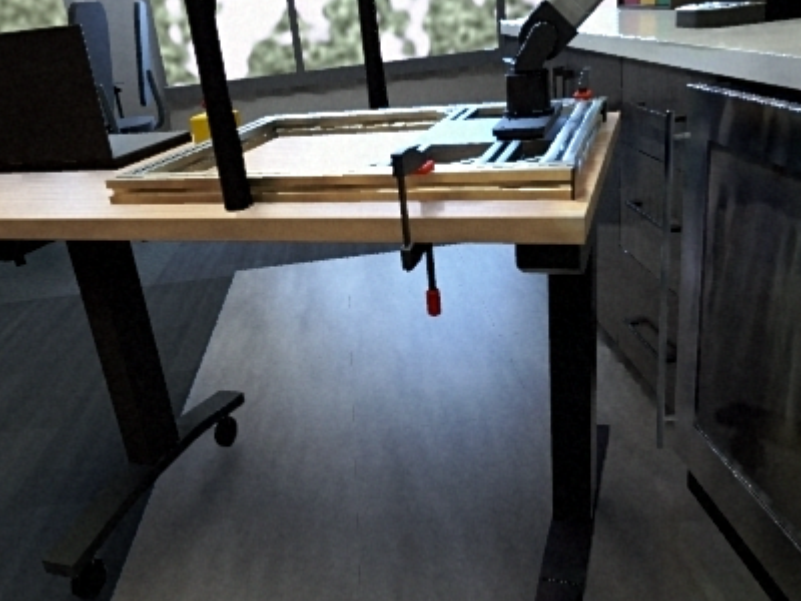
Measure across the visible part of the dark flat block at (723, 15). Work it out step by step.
Actual size: about 18.5 cm
Edge pixels: (674, 15), (764, 15)
Size in the image = 764 - 674 = 90 px
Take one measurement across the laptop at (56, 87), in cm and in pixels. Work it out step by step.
Actual size: about 24.4 cm
Edge pixels: (49, 26), (66, 172)
Size in the image = sqrt((66 - 49)^2 + (172 - 26)^2) = 147 px
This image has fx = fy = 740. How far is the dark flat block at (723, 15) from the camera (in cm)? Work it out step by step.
Distance = focal length * actual size / size in the image = 740 * 18.5 / 90 = 152.1 cm
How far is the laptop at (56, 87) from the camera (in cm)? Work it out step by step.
Distance = focal length * actual size / size in the image = 740 * 24.4 / 147 = 122.8 cm
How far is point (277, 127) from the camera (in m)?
1.422
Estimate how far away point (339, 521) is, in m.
1.541
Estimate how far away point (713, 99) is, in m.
1.133
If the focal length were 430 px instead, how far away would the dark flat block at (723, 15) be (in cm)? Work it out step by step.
Distance = focal length * actual size / size in the image = 430 * 18.5 / 90 = 88.4 cm
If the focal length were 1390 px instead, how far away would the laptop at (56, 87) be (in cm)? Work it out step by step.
Distance = focal length * actual size / size in the image = 1390 * 24.4 / 147 = 230.7 cm
